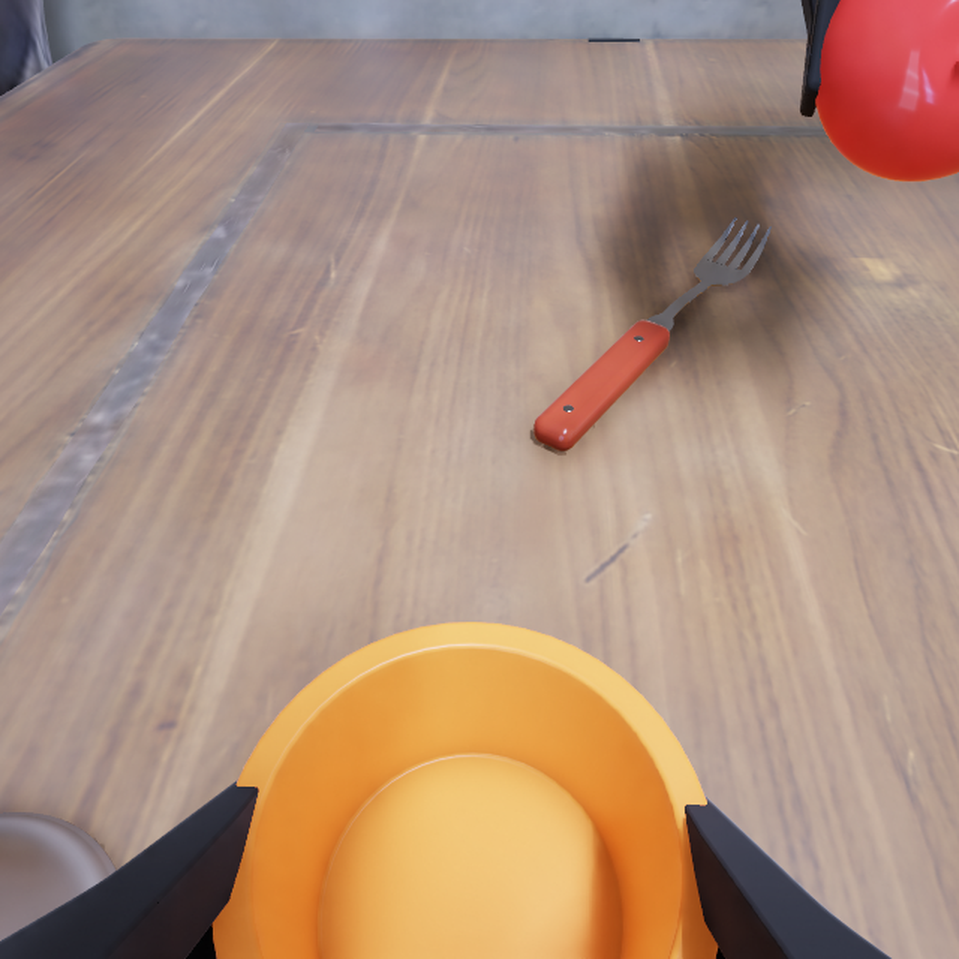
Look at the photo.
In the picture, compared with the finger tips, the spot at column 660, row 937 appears lower.
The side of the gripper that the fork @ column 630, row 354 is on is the right.
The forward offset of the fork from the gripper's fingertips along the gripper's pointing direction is 8.5 in.
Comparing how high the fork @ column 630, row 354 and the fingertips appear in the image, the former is higher.
